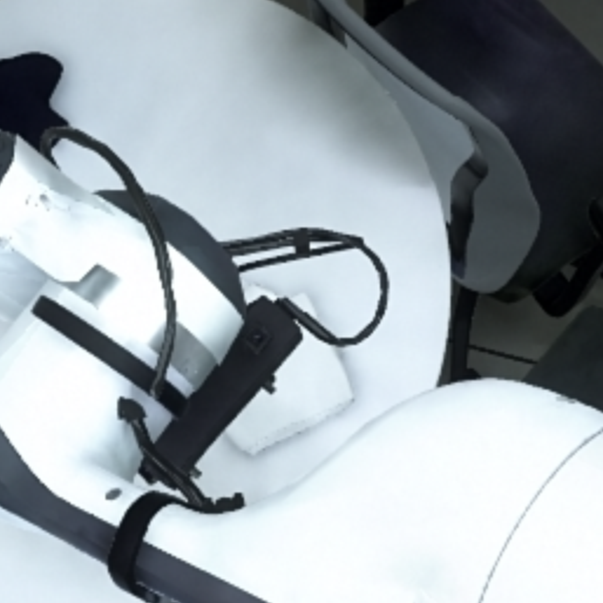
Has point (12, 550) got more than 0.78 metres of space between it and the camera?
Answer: yes
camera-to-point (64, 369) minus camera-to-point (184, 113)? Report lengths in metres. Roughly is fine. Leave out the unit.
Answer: -0.8
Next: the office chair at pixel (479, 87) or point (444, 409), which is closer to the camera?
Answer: point (444, 409)
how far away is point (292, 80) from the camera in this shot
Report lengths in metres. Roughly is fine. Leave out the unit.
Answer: 1.2
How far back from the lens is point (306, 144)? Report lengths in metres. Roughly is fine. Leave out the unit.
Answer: 1.2
